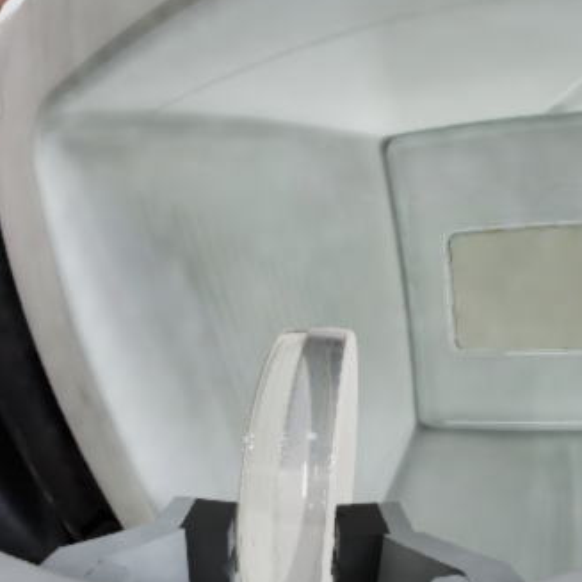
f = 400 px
Query: Does reaching the surface at (61, 420) mean moving the hand left or right?
Result: Left
Query: Left of the end effector or right of it, where's the surface at (426, 191)?
Result: Right
Query: From the camera, how far is the surface at (61, 420) in inches?
Result: 4.8 in
Query: wrist camera: gripper needs up or down to point at the surface at (61, 420)?
Result: Up
